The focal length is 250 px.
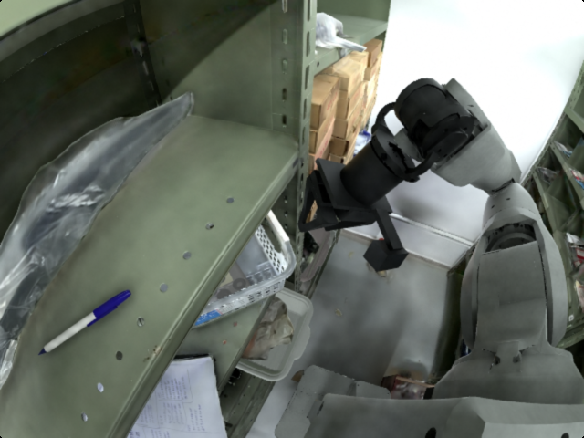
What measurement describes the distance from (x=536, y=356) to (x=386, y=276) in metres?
1.89

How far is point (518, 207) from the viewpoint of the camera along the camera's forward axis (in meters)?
0.25

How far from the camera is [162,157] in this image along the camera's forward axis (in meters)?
0.33

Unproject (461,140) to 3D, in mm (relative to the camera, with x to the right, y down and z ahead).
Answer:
(154, -71, 184)

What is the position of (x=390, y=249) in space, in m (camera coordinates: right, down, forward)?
(0.099, 0.031, 0.239)

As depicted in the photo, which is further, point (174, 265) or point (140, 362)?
point (174, 265)

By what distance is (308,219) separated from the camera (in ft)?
1.85

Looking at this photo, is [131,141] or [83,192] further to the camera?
[131,141]

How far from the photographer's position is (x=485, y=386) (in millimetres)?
108

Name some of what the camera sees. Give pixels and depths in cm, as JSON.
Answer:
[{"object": "white basket", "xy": [253, 264], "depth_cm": 50.1}, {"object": "blue white pen", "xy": [88, 319], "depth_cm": 16.9}]

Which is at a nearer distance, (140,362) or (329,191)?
(140,362)

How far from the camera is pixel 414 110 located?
196 millimetres

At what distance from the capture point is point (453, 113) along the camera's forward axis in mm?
166

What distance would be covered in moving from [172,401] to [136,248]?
296 millimetres

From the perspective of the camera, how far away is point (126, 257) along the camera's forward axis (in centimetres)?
22.4

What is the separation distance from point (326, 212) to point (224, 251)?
120 mm

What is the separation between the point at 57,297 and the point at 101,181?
0.15 meters

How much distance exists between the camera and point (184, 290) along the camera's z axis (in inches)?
8.06
